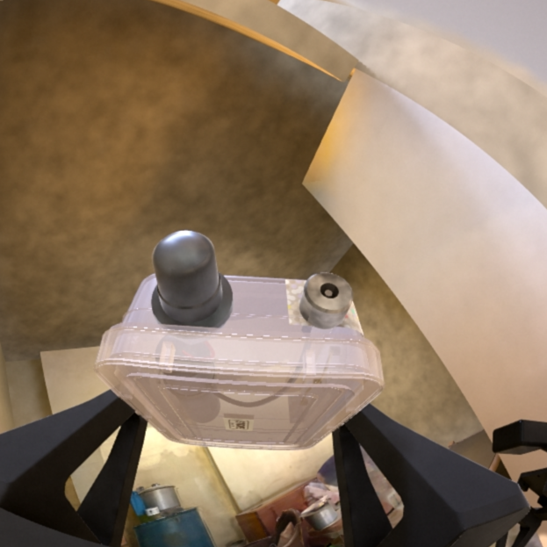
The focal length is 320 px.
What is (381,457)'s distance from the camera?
6.7 cm

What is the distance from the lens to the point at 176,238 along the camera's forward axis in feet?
0.202

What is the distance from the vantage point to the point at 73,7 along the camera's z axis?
96.0cm

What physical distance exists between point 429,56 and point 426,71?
0.066m

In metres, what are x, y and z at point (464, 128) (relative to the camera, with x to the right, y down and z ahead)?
(0.598, -0.460, 0.813)

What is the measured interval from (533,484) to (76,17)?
2.083 m

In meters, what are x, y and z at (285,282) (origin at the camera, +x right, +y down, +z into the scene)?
(0.003, 0.002, 0.082)

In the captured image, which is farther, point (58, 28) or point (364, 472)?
point (58, 28)

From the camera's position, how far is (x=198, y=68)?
158.1 centimetres

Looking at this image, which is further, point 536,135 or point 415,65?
point 415,65

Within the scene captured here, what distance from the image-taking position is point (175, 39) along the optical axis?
4.529 feet

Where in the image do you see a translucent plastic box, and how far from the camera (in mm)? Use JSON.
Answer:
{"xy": [212, 386], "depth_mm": 72}

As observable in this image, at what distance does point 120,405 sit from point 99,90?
1.906 metres

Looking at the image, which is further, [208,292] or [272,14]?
[272,14]

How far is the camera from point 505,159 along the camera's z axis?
0.727 metres

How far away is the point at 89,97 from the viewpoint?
138.6 centimetres

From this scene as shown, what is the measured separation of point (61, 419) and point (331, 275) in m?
0.074

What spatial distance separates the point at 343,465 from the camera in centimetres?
9.0
